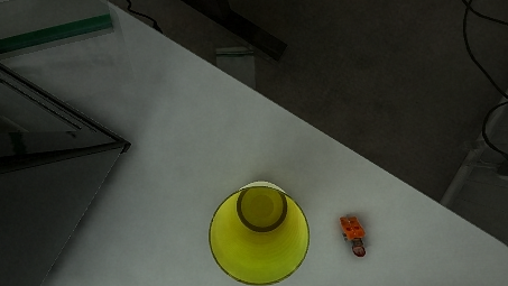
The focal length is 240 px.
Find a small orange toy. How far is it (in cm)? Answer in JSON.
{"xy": [358, 248], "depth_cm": 25.5}
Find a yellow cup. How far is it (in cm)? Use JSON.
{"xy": [257, 247], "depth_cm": 23.3}
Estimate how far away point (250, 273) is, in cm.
19.5
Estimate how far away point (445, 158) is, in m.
1.00
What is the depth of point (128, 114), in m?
0.27
